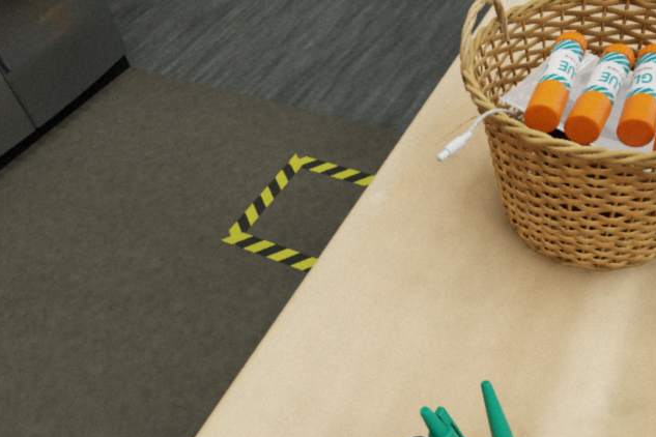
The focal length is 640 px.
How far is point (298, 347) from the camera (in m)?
0.401
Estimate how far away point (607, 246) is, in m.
0.385
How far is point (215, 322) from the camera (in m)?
1.637
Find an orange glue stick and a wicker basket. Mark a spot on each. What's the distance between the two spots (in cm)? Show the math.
Orange glue stick: at (563, 60), depth: about 37.0 cm
Wicker basket: at (640, 251), depth: about 38.9 cm
Difference in the image plane: about 12.3 cm
Depth difference = 38.9 - 37.0 = 1.9 cm
Straight-line distance = sqrt(difference in the image plane^2 + depth difference^2) = sqrt(12.3^2 + 1.9^2) = 12.4 cm
